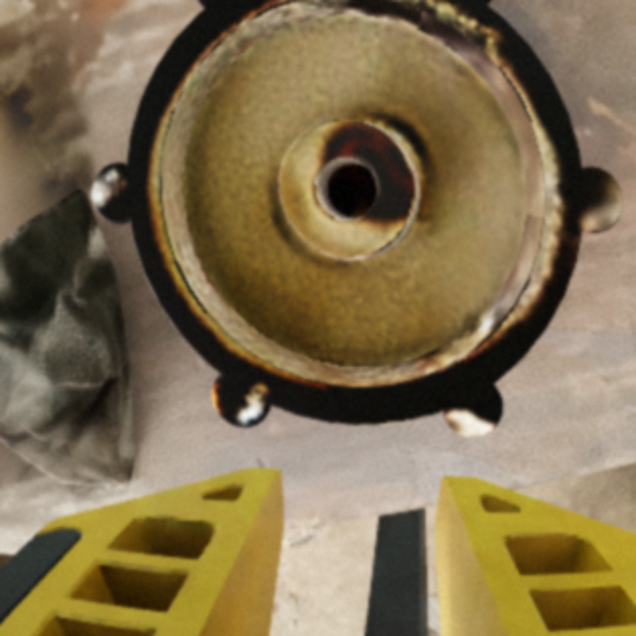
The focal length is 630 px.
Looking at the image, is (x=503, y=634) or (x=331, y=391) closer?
(x=503, y=634)

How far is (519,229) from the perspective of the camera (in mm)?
239

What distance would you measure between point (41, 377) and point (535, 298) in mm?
227

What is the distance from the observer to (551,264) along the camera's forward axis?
225mm

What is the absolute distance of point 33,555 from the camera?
0.207 feet

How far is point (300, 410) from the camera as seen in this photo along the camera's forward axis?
250 millimetres

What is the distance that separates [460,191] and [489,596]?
7.83 inches

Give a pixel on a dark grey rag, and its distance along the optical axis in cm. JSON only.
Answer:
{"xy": [31, 306], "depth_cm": 29.1}

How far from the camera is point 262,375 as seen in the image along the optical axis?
0.249 meters

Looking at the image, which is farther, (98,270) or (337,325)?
(98,270)

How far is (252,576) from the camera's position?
0.248 ft

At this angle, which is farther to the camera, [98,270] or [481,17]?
[98,270]

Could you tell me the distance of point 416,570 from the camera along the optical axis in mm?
497

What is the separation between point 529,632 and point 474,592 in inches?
0.59

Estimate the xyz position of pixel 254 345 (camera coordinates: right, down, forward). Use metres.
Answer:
(-0.026, 0.011, 0.254)

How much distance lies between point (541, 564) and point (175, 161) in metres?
0.216

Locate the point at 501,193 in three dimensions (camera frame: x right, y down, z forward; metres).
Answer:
(0.071, -0.049, 0.237)

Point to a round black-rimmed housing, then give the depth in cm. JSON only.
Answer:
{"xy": [408, 191], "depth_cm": 22.1}

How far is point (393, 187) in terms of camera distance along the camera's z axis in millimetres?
222
